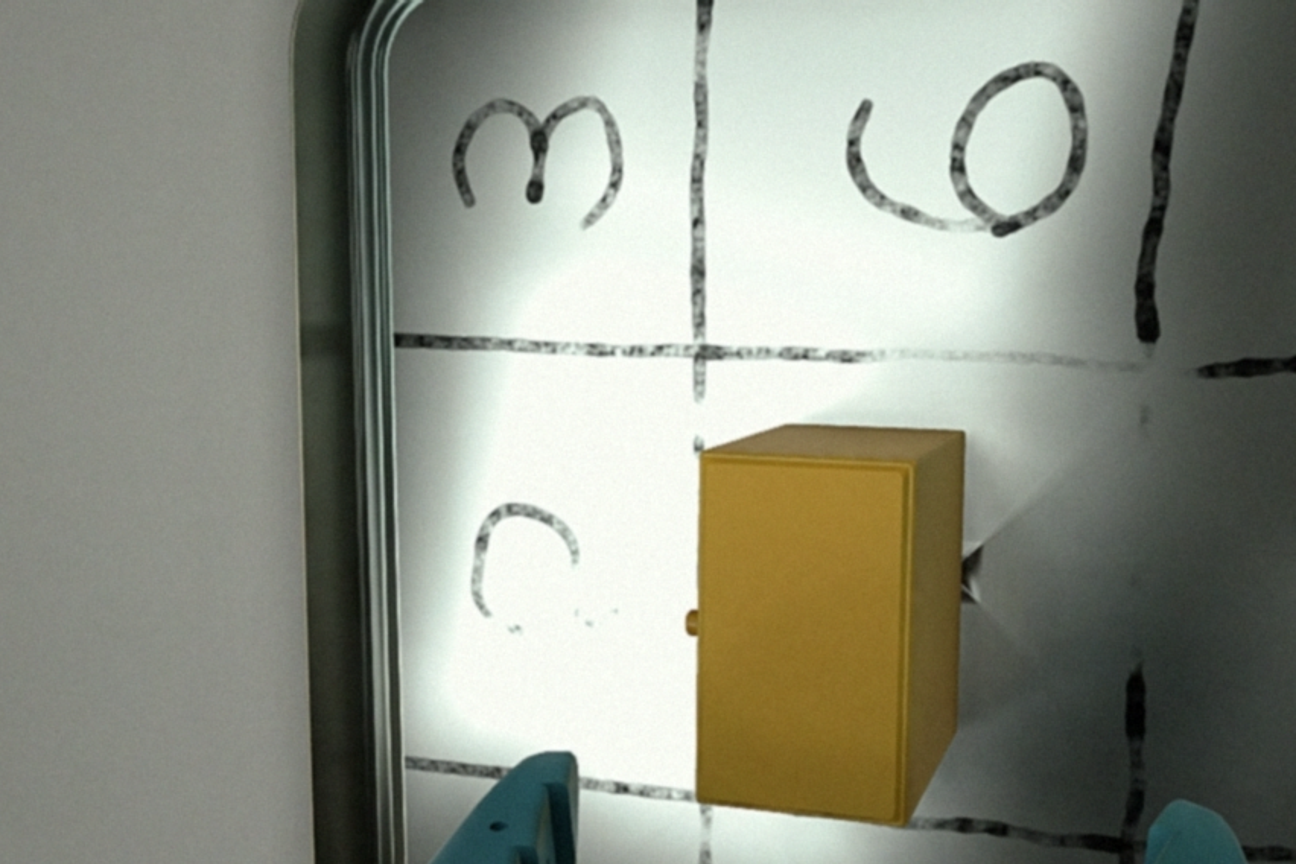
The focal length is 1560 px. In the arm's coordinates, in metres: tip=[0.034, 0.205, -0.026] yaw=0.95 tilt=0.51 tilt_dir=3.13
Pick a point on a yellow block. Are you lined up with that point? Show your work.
Yellow block: at (867, 630)
Where the gripper would land: (754, 743)
Offset right in the picture ≈ 0.012 m
Offset up in the picture ≈ 0.014 m
Picture right, in the arm's axes = (cos(yaw), sin(yaw)) = (cos(0.95), sin(0.95)) = (0.582, 0.813)
Picture up, in the arm's axes = (-sin(yaw), cos(yaw)) = (-0.813, 0.582)
Move = offset right × picture right + offset up × picture up = 0.012 × (0.582, 0.813) + 0.014 × (-0.813, 0.582) = (-0.004, 0.018) m
Goal = tip + move = (0.034, 0.205) + (-0.004, 0.018) = (0.030, 0.223) m
Distance to move = √((-0.004)² + 0.018²) = 0.018 m
Lined up (within 0.02 m)? 0.018 < 0.02, so yes
